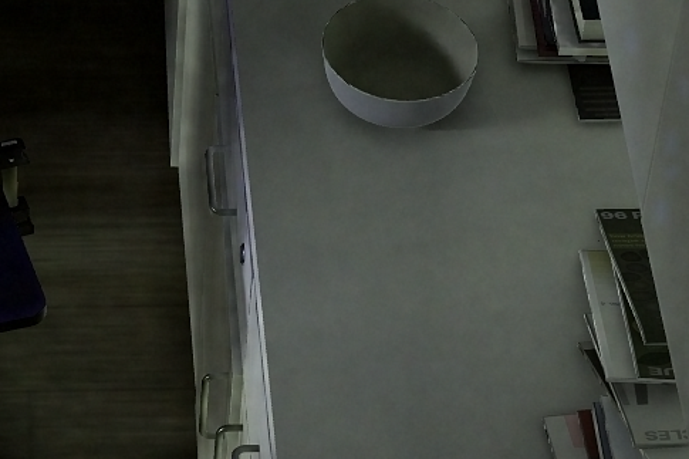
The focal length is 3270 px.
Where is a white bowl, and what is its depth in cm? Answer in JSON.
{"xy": [378, 47], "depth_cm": 360.9}
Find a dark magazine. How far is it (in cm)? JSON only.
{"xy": [659, 365], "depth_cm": 320.5}
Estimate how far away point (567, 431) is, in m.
3.25
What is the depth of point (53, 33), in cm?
486.1
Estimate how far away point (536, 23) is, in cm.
363.8
